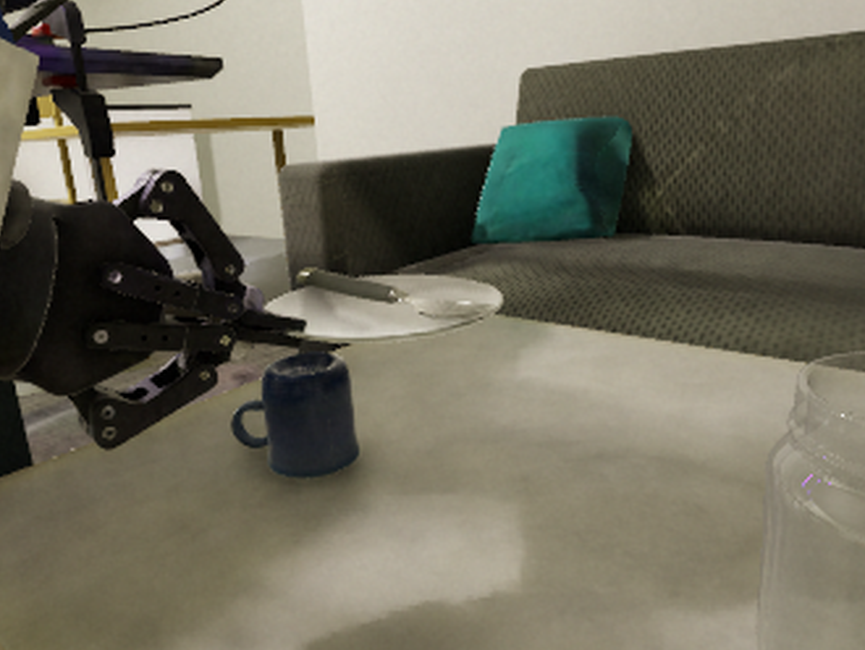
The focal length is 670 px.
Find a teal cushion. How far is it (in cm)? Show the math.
Pixel: (554, 203)
Opposite edges: (484, 180), (623, 180)
Apparent size = 623 - 484 = 139 px
Real size ≈ 24.2 cm
Distance from the camera = focal length × real size / apparent size = 670 × 24.2 / 139 = 116.6 cm
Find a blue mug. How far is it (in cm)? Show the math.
Pixel: (297, 446)
Opposite edges: (285, 356), (300, 479)
Apparent size = √((300 - 285)² + (479 - 356)²) = 124 px
Real size ≈ 8.1 cm
Distance from the camera = focal length × real size / apparent size = 670 × 8.1 / 124 = 43.8 cm
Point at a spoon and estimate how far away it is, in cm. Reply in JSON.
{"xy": [344, 286], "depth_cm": 40.5}
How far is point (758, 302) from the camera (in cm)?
75.8
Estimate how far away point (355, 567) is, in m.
0.34
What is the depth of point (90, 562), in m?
0.36
